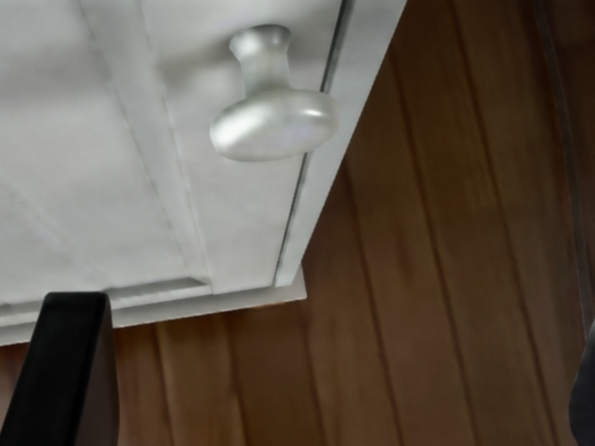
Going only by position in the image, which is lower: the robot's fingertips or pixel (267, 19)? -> The robot's fingertips.
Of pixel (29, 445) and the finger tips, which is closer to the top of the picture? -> The finger tips.
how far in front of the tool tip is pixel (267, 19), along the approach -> Approximately 3.3in.
